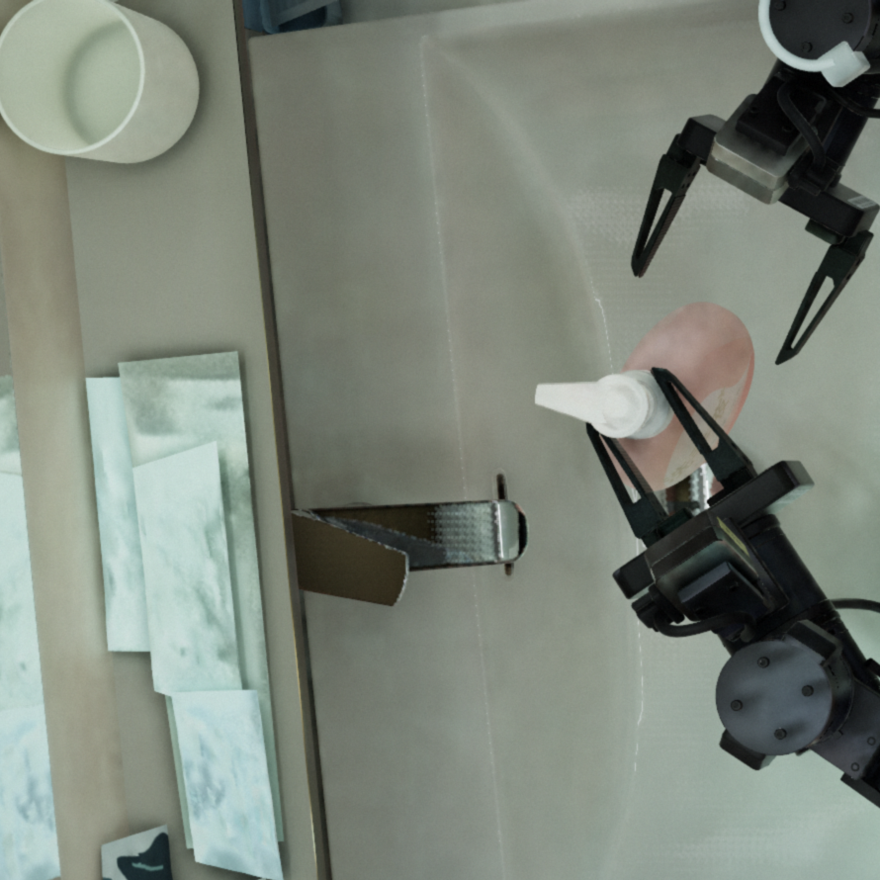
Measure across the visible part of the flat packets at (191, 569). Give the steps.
Physical span ≈ 4.5 cm
Edges: (144, 574), (229, 565)
Span in the image = √((229 - 144)² + (574 - 565)²) = 85 px
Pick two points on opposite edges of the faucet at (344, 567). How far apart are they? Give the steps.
Physical span ≈ 3.6 cm
Edges: (340, 597), (351, 531)
Span in the image = √((351 - 340)² + (597 - 531)²) = 67 px
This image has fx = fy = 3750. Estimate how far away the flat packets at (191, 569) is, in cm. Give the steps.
Distance = focal length × physical span / span in the image = 3750 × 4.5 / 85 = 198.5 cm
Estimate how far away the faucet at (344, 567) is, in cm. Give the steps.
Distance = focal length × physical span / span in the image = 3750 × 3.6 / 67 = 201.5 cm
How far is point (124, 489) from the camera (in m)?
1.932
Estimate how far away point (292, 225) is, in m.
2.187
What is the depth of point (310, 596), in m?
2.187
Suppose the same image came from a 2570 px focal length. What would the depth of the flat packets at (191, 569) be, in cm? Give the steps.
Distance = focal length × physical span / span in the image = 2570 × 4.5 / 85 = 136.1 cm
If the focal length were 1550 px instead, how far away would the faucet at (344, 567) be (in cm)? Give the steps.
Distance = focal length × physical span / span in the image = 1550 × 3.6 / 67 = 83.3 cm
